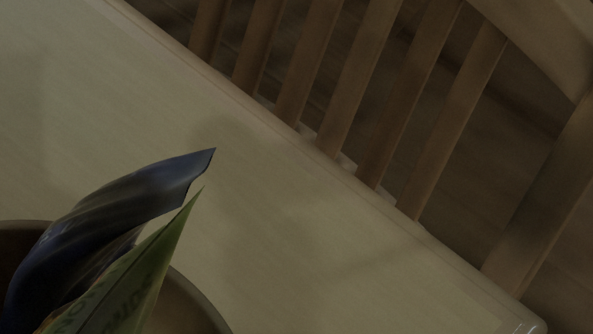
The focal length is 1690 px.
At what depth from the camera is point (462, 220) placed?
2085mm

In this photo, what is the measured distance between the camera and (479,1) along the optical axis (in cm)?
121.6

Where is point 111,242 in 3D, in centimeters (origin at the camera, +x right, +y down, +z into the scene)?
(-9.7, 4.0, 88.6)

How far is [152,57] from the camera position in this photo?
1218 millimetres

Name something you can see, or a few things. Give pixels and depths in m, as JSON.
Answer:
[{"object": "snack packet", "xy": [118, 300], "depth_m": 0.800}]

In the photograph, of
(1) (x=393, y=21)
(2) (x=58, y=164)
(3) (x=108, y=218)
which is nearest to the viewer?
(3) (x=108, y=218)

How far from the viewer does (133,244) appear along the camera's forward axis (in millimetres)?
969

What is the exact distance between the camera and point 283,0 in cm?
135.5

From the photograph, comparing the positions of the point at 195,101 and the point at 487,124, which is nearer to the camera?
the point at 195,101

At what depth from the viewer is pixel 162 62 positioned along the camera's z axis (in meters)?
1.22

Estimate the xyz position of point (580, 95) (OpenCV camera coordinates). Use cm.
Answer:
(19.7, -5.0, 117.9)

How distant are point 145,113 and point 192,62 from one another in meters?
0.06

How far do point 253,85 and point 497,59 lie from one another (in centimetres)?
26.7

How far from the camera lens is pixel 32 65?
1200 mm

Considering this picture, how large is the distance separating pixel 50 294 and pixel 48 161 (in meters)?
0.24

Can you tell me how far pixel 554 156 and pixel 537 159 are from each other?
3.099ft

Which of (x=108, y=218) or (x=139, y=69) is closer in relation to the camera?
(x=108, y=218)

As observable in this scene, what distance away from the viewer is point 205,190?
3.832ft
